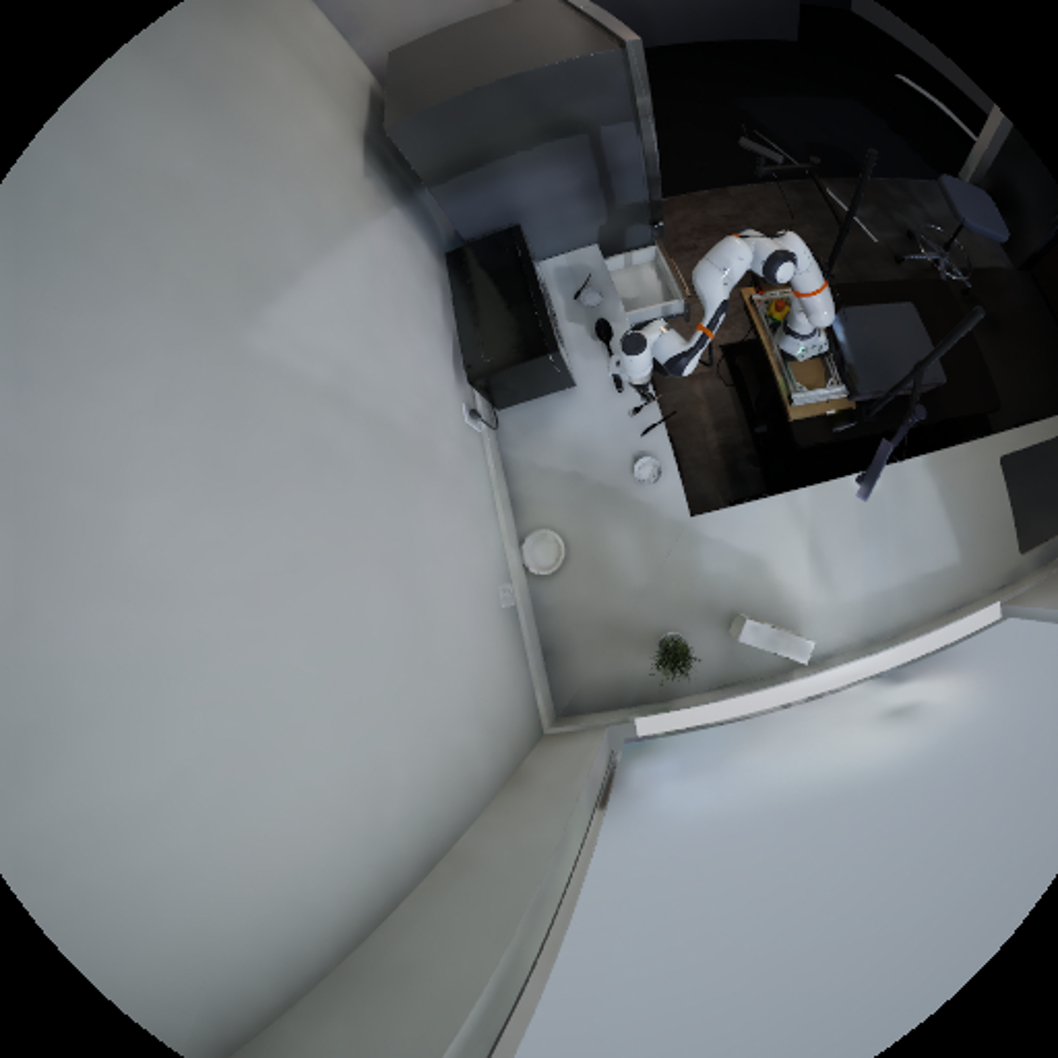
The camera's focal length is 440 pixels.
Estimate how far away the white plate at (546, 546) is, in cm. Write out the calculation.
Real size ≈ 15.5 cm
Opposite edges: (542, 529), (542, 573)
Size in the image = 573 - 529 = 44 px
Depth = focal length · real size / size in the image = 440 · 15.5 / 44 = 155.0 cm
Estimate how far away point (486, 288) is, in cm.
132.5
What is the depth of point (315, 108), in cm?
71.5
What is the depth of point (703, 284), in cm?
92.1
